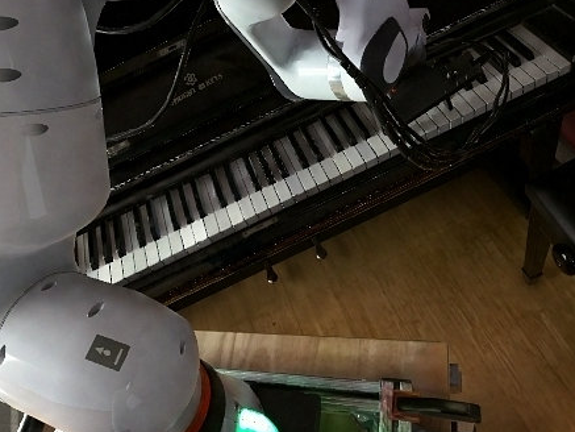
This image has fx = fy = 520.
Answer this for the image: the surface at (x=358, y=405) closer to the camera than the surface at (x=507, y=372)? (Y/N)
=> Y
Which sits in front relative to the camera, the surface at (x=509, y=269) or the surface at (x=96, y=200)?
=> The nearer one is the surface at (x=96, y=200).
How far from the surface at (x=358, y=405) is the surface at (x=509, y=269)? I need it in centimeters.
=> Just about 100.7 centimeters.
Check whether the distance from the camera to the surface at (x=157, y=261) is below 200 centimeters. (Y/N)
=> Y
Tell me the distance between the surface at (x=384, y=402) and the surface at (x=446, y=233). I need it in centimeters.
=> Close to 104.3 centimeters.
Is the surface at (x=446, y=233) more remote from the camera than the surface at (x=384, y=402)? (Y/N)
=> Y
